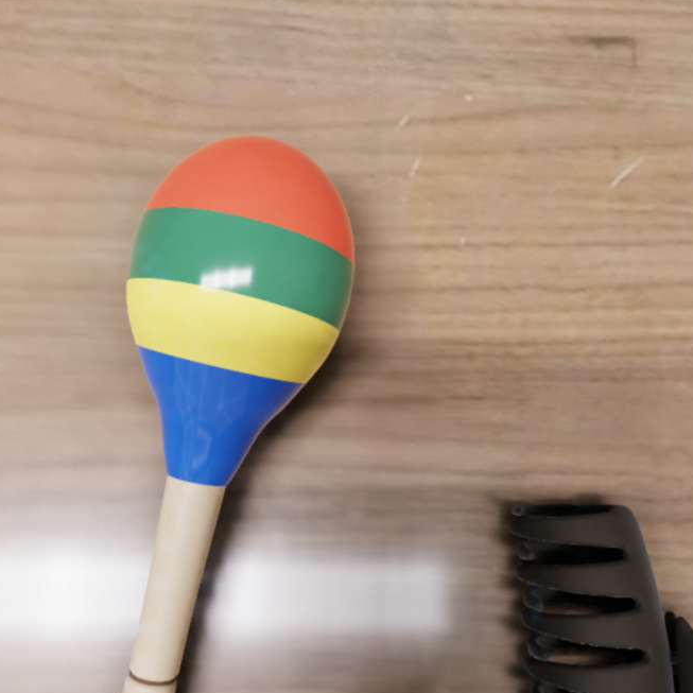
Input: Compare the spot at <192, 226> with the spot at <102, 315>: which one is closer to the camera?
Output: The spot at <192, 226>
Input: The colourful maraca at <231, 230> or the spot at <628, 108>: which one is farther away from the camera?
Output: The spot at <628, 108>
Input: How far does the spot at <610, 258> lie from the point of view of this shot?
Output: 23.5 cm
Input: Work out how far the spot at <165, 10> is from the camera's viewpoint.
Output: 24.2 cm
